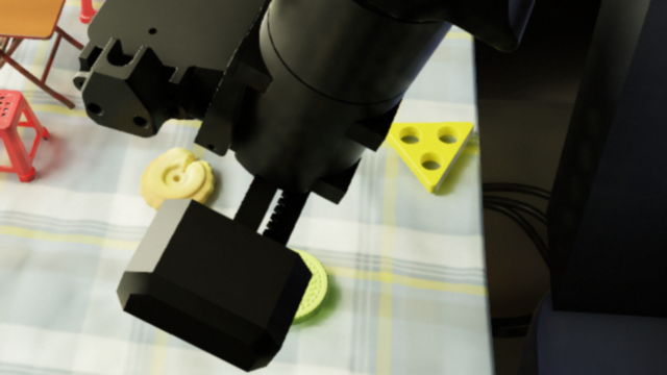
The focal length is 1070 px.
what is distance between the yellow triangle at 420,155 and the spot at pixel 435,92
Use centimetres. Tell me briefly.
About 5.8 cm.
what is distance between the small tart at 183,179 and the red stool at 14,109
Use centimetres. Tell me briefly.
About 9.9 cm.
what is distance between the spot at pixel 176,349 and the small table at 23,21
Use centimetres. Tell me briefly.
About 19.7 cm.
